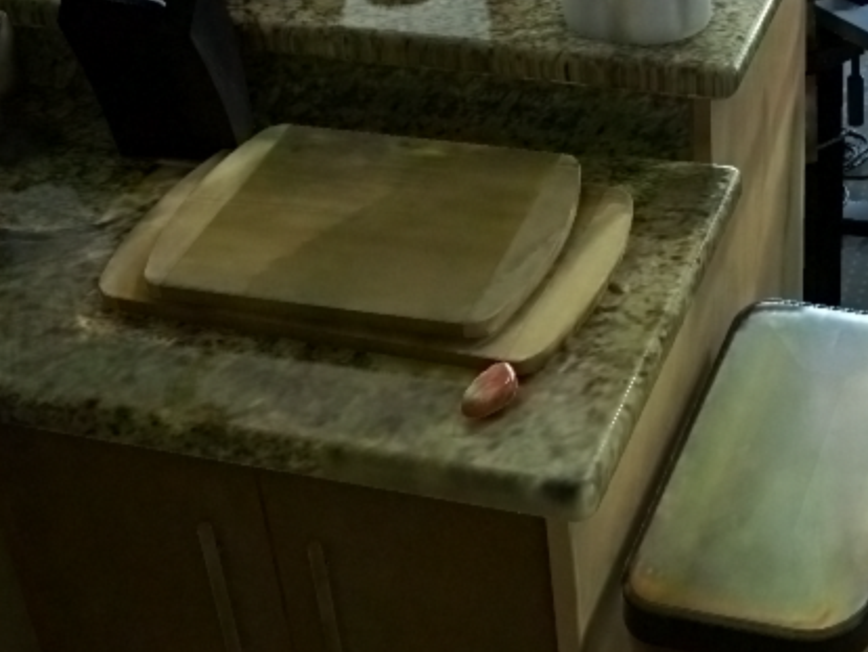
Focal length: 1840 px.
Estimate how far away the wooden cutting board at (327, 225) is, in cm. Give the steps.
Physical size: about 36.8 cm
Edge pixels: (178, 209), (561, 250)
Apparent size = sqrt((561 - 178)^2 + (250 - 209)^2) = 385 px
Depth = focal length * physical size / apparent size = 1840 * 36.8 / 385 = 175.9 cm
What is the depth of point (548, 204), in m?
1.706
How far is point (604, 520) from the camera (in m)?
1.611
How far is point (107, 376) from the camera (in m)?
1.563
